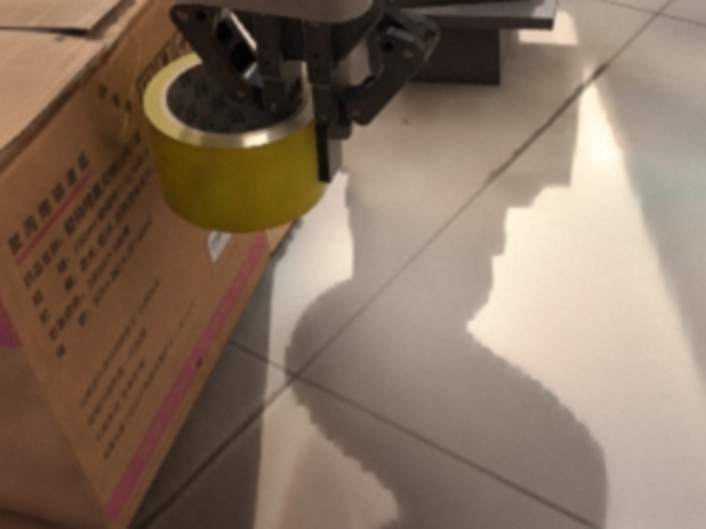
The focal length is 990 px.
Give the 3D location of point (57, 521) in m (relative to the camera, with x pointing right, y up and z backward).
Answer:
(-0.186, -0.163, -0.632)

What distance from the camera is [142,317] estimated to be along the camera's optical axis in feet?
2.023

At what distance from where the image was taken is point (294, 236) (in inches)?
33.06

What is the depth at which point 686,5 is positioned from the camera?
106.2 cm

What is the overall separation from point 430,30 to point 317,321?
0.329 meters

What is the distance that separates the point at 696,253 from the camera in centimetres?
77.2

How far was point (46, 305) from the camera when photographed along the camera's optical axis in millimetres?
518

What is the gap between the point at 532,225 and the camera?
81.8 cm

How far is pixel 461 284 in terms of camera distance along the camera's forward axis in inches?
30.48

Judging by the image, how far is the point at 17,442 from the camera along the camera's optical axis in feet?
1.892

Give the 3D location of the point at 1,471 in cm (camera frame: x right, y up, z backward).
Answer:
(-21.3, -12.7, -61.2)

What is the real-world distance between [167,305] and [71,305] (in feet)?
0.368

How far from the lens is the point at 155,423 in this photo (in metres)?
0.650

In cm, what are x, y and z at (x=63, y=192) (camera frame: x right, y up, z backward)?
(-14.7, 3.6, -51.9)
